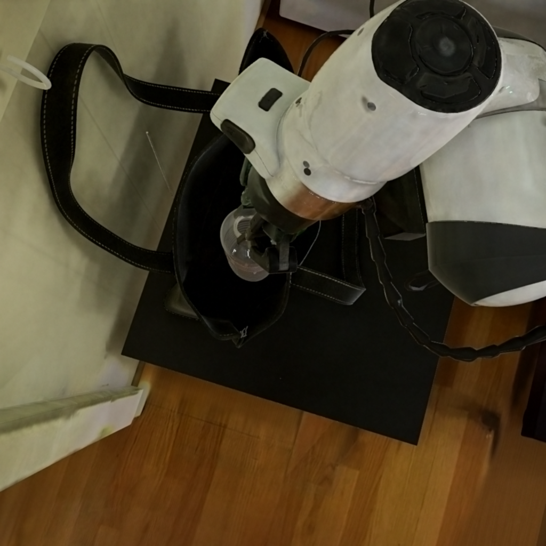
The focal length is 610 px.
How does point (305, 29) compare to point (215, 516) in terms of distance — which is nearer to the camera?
point (215, 516)

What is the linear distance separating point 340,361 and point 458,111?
2.684 ft

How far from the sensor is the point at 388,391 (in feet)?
3.60

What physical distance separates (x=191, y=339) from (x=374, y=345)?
33.0 cm

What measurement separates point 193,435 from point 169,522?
0.21 m

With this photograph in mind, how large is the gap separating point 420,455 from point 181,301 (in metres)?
0.90

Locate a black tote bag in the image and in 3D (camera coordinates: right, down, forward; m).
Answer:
(195, 209), at (-0.128, -0.105, 1.005)

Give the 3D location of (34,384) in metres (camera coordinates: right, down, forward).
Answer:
(-0.308, 0.144, 0.791)

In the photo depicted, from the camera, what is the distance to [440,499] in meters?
1.50

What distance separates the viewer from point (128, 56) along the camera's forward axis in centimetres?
75.2

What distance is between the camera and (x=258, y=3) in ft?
5.20

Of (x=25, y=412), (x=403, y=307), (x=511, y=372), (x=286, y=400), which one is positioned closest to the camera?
(x=403, y=307)

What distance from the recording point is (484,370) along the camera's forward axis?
5.113 feet

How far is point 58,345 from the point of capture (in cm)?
83.8

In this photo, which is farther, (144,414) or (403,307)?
(144,414)

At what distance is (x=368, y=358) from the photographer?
3.626 ft

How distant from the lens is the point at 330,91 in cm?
35.5

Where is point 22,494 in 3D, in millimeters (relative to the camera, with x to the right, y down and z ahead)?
(-599, 529, 1461)
